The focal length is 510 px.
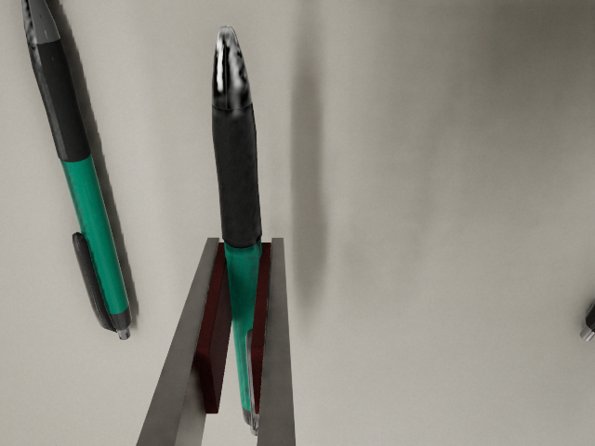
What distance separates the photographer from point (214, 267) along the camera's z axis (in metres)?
0.137

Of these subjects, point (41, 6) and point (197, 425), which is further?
point (41, 6)

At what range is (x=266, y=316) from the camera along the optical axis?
12.2 cm

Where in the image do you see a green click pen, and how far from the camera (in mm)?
[244, 210], 129 mm

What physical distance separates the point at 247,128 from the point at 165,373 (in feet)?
0.186

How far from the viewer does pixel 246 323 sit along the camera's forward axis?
151 mm

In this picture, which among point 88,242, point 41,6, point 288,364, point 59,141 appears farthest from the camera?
point 88,242

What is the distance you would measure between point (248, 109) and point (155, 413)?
0.067m

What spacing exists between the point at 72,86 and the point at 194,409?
10.8 cm

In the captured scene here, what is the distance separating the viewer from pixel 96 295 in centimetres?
20.0

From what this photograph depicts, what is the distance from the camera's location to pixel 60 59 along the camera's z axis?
154mm

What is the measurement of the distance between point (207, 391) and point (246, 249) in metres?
0.037

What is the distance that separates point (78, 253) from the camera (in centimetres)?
18.8

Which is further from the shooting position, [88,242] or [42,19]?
[88,242]

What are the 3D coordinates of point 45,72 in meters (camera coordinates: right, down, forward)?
(-0.076, -0.045, 0.153)

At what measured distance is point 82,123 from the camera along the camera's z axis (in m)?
0.168

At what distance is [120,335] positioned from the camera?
22.1 centimetres

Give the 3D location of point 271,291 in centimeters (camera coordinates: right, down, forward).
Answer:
(-0.6, 1.7, 12.8)
